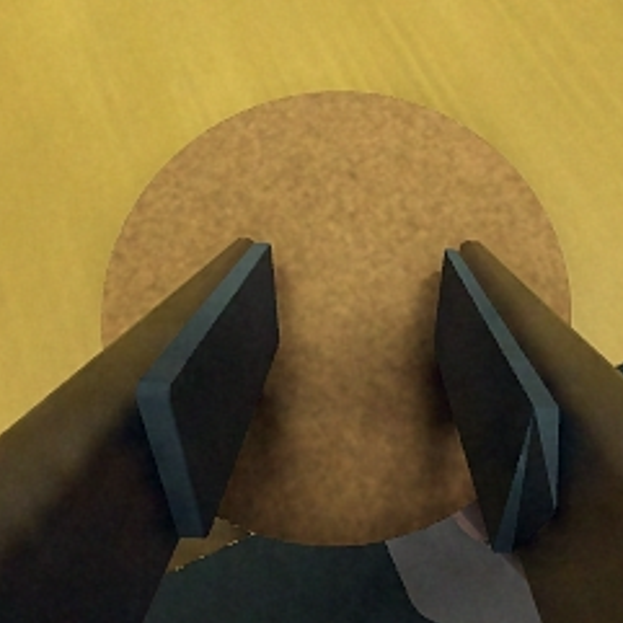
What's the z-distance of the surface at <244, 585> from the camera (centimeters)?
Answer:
The surface at <244, 585> sits about 75.6 centimeters away.
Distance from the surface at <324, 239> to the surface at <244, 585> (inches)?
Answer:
I'd say 34.2 inches.
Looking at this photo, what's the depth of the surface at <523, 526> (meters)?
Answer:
Maybe 0.037 meters.
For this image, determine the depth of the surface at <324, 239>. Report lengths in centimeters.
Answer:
It's roughly 8.7 centimeters from the lens.
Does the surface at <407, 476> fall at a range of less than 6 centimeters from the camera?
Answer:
No.
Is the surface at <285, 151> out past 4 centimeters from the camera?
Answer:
Yes.
